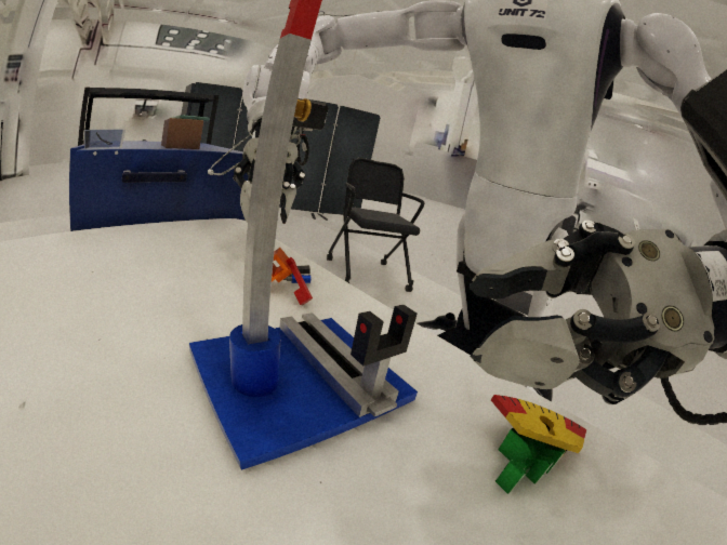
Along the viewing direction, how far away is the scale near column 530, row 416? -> 8.1 inches
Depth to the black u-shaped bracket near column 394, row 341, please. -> 8.6 inches
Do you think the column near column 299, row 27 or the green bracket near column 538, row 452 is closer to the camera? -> The column
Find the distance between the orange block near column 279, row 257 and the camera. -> 14.8 inches
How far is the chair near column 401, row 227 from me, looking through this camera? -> 86.0 inches
